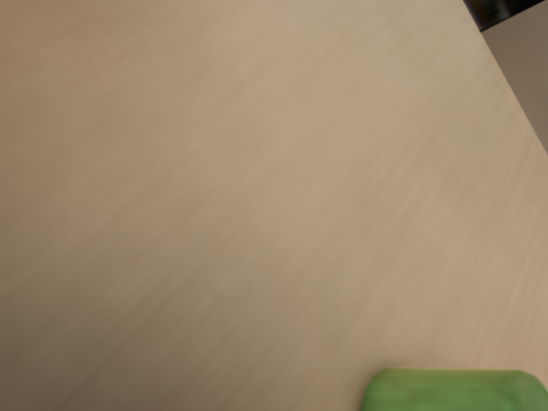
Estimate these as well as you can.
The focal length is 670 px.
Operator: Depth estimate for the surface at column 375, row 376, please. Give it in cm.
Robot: 38.7 cm
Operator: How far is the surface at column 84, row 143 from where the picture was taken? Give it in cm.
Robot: 29.1 cm
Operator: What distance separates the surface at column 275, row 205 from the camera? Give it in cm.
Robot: 37.0 cm
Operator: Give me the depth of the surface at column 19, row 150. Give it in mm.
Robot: 267 mm
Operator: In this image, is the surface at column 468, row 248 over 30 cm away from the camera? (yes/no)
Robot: yes
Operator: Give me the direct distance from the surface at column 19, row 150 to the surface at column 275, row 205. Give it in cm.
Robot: 14.9 cm
